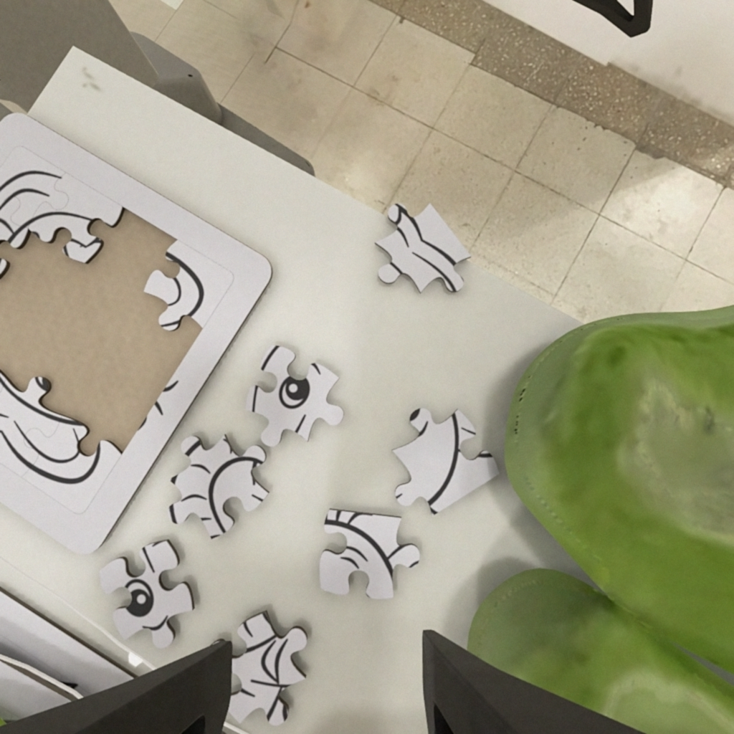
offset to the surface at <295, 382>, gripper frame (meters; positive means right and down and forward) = -0.02, -0.07, 0.04
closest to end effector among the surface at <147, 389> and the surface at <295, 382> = surface at <295, 382>
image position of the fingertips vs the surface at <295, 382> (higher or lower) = lower
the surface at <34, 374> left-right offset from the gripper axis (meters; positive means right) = -0.12
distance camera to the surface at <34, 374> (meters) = 0.14
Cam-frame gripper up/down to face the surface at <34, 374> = up
